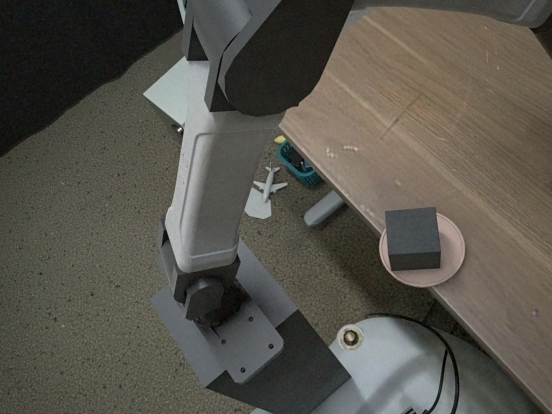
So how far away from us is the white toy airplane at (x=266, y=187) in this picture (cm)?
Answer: 167.5
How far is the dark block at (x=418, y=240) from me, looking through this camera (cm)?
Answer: 52.1
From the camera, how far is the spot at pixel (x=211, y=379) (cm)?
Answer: 57.2
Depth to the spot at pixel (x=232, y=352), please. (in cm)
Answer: 55.9
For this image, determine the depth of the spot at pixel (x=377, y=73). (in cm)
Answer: 71.1
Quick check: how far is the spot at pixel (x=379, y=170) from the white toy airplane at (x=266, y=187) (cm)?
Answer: 105.0
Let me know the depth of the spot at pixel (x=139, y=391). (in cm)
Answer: 148.7
